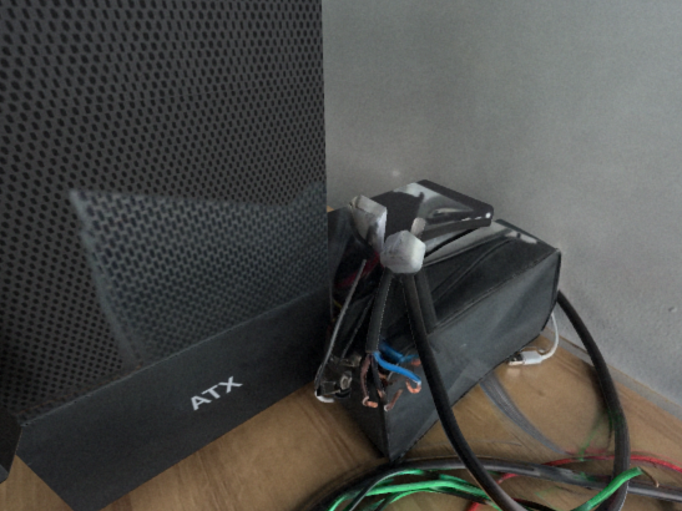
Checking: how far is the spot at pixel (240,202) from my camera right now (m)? 0.178
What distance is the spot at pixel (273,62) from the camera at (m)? 0.158
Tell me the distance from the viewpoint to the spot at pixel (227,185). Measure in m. 0.170
